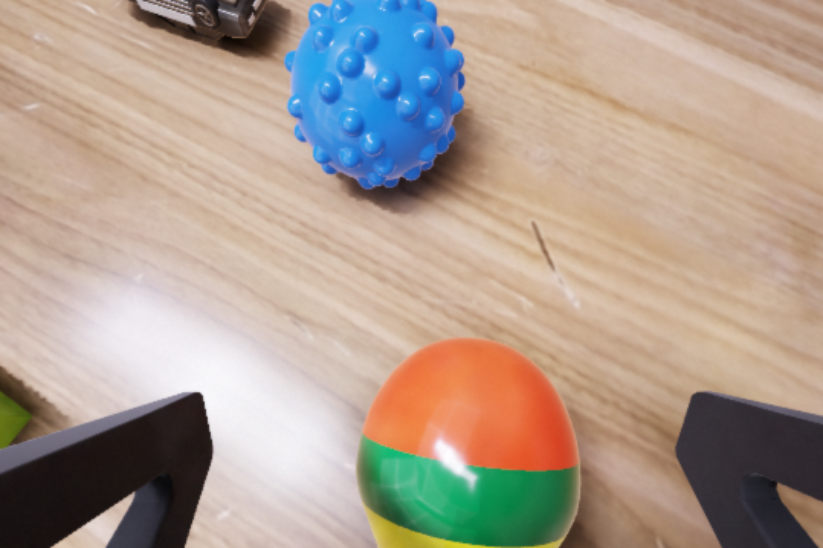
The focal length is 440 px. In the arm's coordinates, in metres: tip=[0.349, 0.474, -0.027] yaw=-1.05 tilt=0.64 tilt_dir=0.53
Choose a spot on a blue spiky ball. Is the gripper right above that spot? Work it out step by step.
Blue spiky ball: at (376, 75)
Going straight down, the gripper lands at: (435, 422)
Offset right in the picture ≈ -0.015 m
Offset up in the picture ≈ 0.097 m
Picture right, in the arm's axes = (cos(yaw), sin(yaw)) = (cos(-1.05), sin(-1.05)) = (0.498, -0.867)
Picture up, in the arm's axes = (-sin(yaw), cos(yaw)) = (0.867, 0.498)
Move = offset right × picture right + offset up × picture up = -0.015 × (0.498, -0.867) + 0.097 × (0.867, 0.498) = (0.077, 0.061) m
Target = tip + move = (0.349, 0.474) + (0.077, 0.061) = (0.426, 0.535) m
Distance to move = √(0.077² + 0.061²) = 0.098 m
Lined up (within 0.02 m)? 0.098 ≥ 0.02, so no
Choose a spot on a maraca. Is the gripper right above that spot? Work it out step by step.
Maraca: at (483, 472)
Going straight down, the gripper lands at: (435, 422)
Offset right in the picture ≈ 0.010 m
Offset up in the picture ≈ -0.010 m
Picture right, in the arm's axes = (cos(yaw), sin(yaw)) = (cos(-1.05), sin(-1.05)) = (0.498, -0.867)
Picture up, in the arm's axes = (-sin(yaw), cos(yaw)) = (0.867, 0.498)
Move = offset right × picture right + offset up × picture up = 0.010 × (0.498, -0.867) + (-0.010) × (0.867, 0.498) = (-0.004, -0.014) m
Target = tip + move = (0.349, 0.474) + (-0.004, -0.014) = (0.345, 0.460) m
Distance to move = √((-0.004)² + (-0.014)²) = 0.015 m
Lined up (within 0.02 m)? 0.015 < 0.02, so yes
